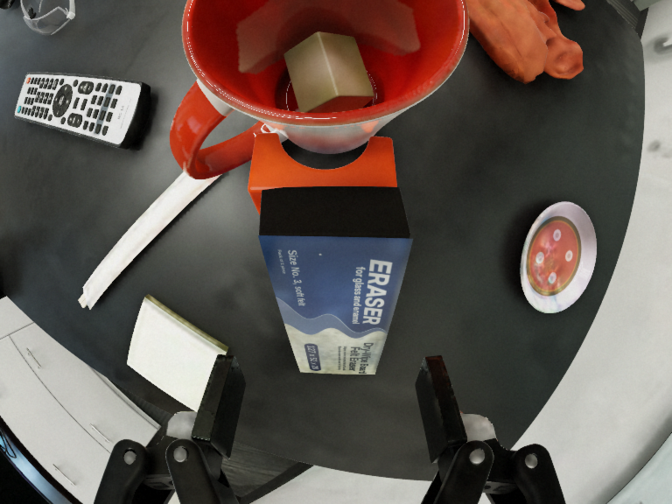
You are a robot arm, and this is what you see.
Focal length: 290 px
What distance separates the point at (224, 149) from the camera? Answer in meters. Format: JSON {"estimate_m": 0.140}
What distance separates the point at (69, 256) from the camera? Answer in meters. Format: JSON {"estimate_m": 0.189}
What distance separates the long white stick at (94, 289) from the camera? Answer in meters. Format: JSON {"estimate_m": 0.187}
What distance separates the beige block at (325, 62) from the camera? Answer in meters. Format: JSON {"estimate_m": 0.121}
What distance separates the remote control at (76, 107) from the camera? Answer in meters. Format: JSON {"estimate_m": 0.145}
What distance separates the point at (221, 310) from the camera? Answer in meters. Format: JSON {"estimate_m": 0.197}
